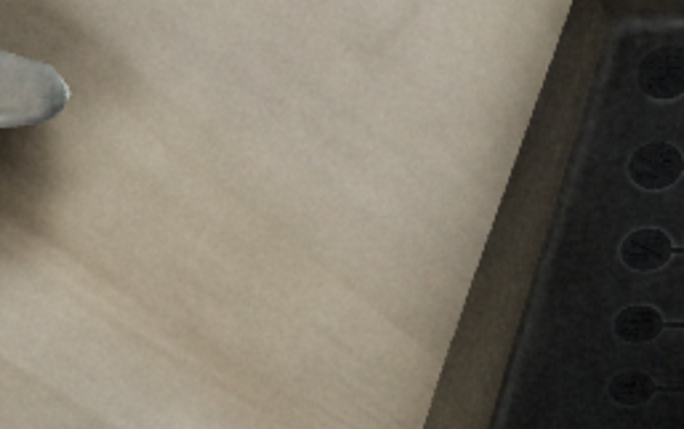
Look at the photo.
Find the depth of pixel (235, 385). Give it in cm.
26.5 cm
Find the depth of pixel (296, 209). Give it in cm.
22.1 cm
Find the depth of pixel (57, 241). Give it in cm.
23.7 cm
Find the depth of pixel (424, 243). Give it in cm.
22.3 cm
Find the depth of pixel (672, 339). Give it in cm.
19.7 cm
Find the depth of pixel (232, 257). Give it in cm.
23.3 cm
